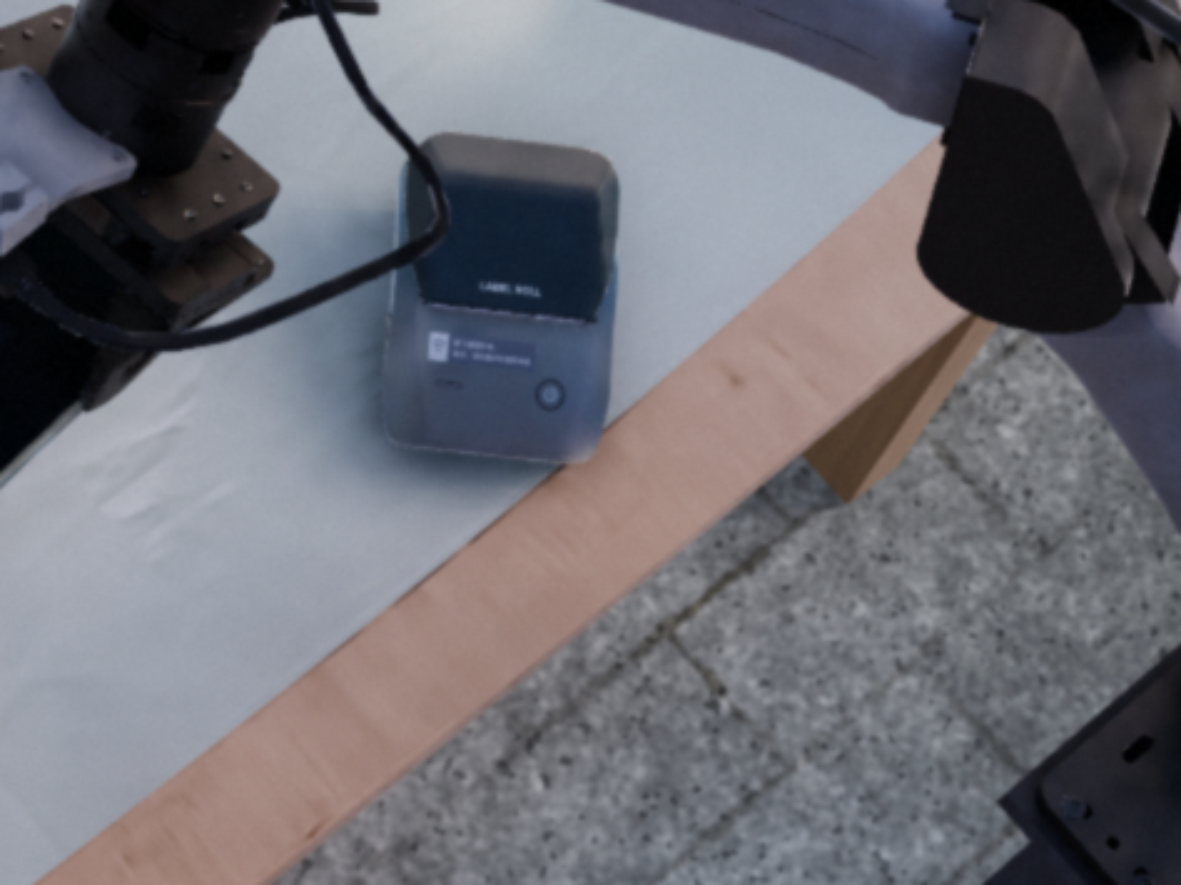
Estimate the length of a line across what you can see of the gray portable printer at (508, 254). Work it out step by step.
Physical size ≈ 12.7 cm
Endpoints: (487, 456), (521, 140)
Size in the image = √((521 − 487)² + (456 − 140)²) = 318 px
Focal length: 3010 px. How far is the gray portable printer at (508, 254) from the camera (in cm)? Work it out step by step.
Distance from the camera = focal length × physical size / size in the image = 3010 × 12.7 / 318 = 120.2 cm
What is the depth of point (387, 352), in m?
1.16
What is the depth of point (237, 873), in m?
1.09
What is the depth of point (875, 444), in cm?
171.2
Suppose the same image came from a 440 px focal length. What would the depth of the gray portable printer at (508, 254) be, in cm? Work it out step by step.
Distance from the camera = focal length × physical size / size in the image = 440 × 12.7 / 318 = 17.6 cm
